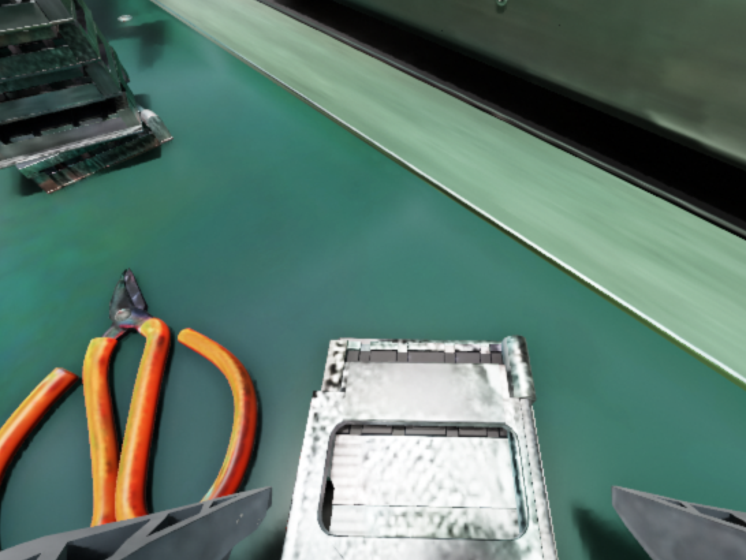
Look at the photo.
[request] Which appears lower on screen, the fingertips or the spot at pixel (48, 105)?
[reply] The fingertips.
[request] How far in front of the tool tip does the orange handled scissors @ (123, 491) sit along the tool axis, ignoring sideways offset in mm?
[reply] 24 millimeters.
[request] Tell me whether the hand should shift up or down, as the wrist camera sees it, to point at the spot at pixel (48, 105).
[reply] Up.
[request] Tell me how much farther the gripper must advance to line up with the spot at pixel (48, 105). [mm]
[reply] 83 millimeters.
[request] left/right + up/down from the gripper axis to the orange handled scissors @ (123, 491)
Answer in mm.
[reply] Left by 97 millimeters; down by 10 millimeters.
